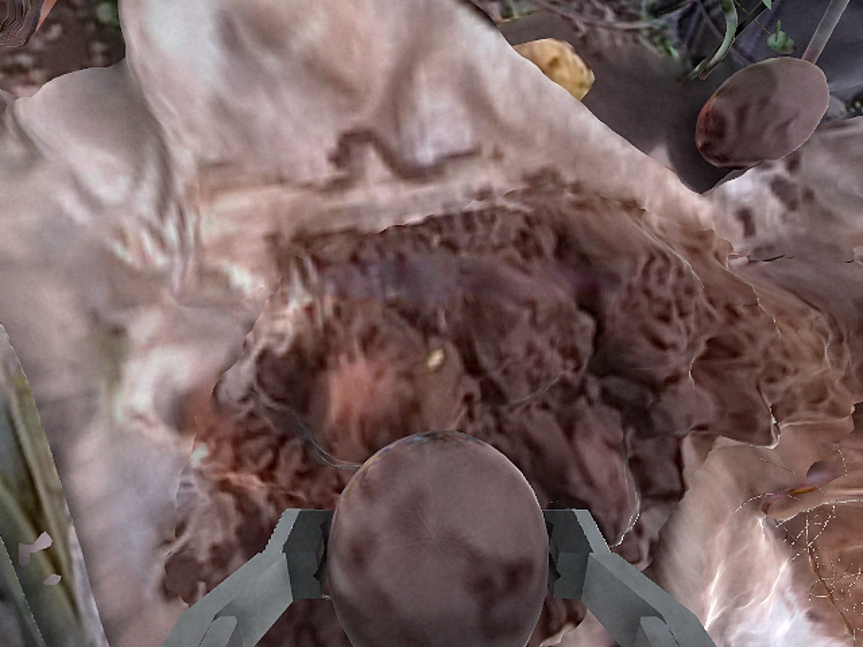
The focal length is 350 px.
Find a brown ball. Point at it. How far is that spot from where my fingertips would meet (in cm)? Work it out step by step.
Where the fingertips would meet: at (436, 521), depth ≈ 11.9 cm
Brown ball: at (479, 574), depth ≈ 8.5 cm
Forward = object depth - fingertip depth = 8.5 - 11.9 = -3.4 cm
Right of the fingertips ≈ 1.0 cm
Down from the fingertips ≈ -0.6 cm
Total distance = √(forward² + right² + down²) = √((-3.4)² + 1.0² + (-0.6)²) = 3.6 cm
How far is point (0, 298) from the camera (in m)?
0.186
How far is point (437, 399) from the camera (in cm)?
16.2
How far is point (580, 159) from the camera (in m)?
0.237
